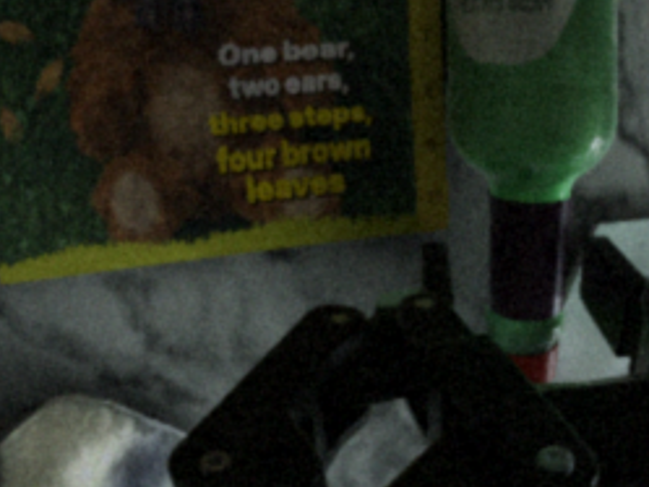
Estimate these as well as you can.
Compare pixel [637, 149] with the green bottle at pixel [546, 89]: which one is closer to the camera?

the green bottle at pixel [546, 89]

Give me the depth of pixel [462, 180].

roughly 7 inches

What is the depth separation between pixel [553, 32] and pixel [61, 199], the farther of the two?

roughly 1 inch

Is pixel [84, 345] more than 3.8 inches from where the picture was taken?

yes

How far does pixel [426, 105] lie from the point of view of this shot?

roughly 6 inches

Is distance camera to pixel [389, 121] smaller than 3 inches?

no

Say how far pixel [462, 180] is from the green bottle at pixel [546, 89].

roughly 2 inches

